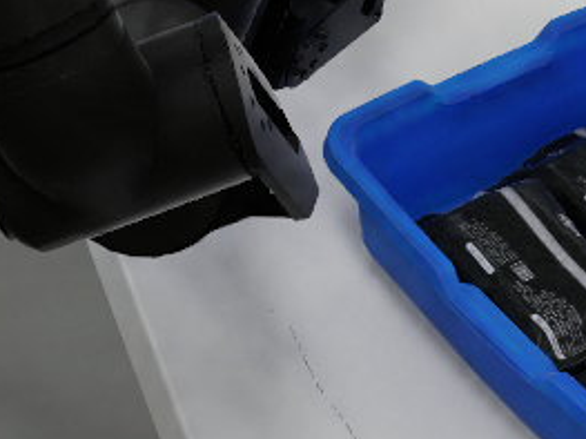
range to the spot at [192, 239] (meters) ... 2.55
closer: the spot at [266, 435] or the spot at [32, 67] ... spot at [32, 67]
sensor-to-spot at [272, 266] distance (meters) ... 2.83
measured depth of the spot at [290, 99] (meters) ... 2.93
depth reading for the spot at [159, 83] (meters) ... 2.43
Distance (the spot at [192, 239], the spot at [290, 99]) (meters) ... 0.39
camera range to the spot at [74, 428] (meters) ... 3.77
